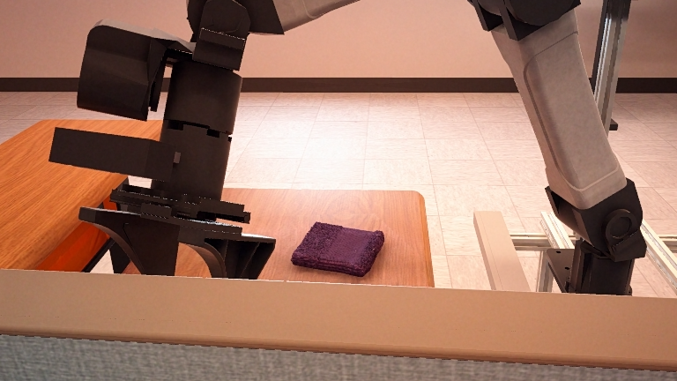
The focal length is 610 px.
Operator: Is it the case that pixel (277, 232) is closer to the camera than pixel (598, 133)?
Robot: no
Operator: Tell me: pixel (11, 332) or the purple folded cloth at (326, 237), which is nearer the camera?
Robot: pixel (11, 332)
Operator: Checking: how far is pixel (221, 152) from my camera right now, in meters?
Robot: about 0.486 m
